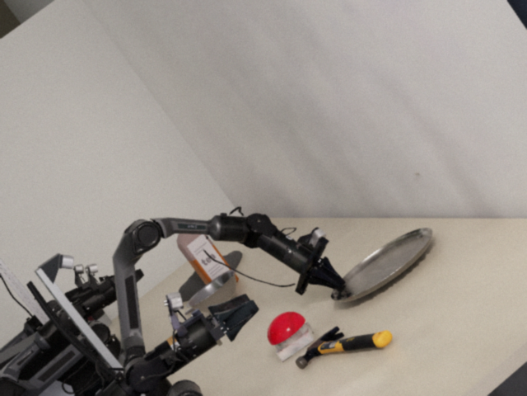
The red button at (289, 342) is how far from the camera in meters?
2.84 metres
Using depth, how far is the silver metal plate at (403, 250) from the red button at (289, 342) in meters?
0.33 metres
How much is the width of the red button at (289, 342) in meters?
0.08 metres
